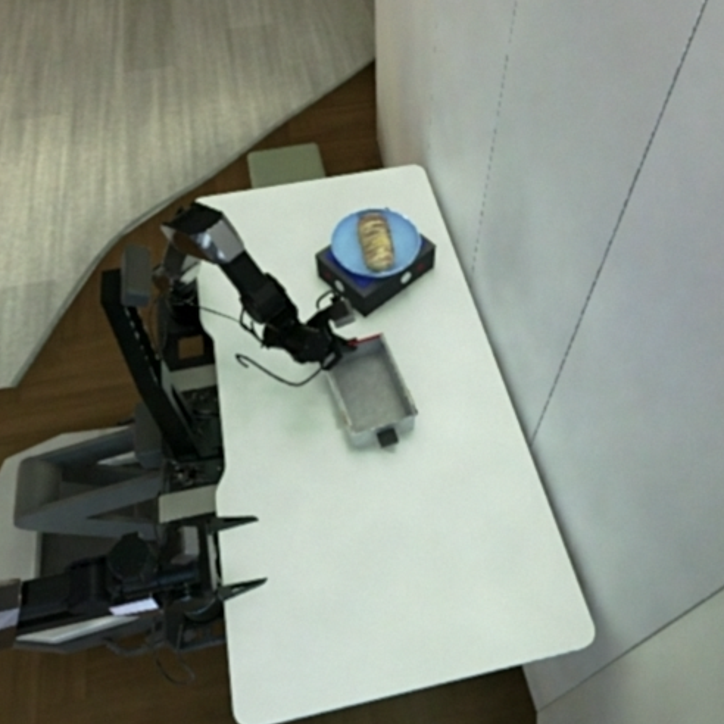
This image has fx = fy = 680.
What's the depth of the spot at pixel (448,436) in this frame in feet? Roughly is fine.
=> 4 feet
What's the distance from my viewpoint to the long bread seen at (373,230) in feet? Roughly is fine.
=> 5 feet
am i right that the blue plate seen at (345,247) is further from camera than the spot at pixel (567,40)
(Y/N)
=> Y
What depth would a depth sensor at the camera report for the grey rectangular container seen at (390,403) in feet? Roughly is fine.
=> 4 feet
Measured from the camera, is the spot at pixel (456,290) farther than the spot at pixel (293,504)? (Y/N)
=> Y
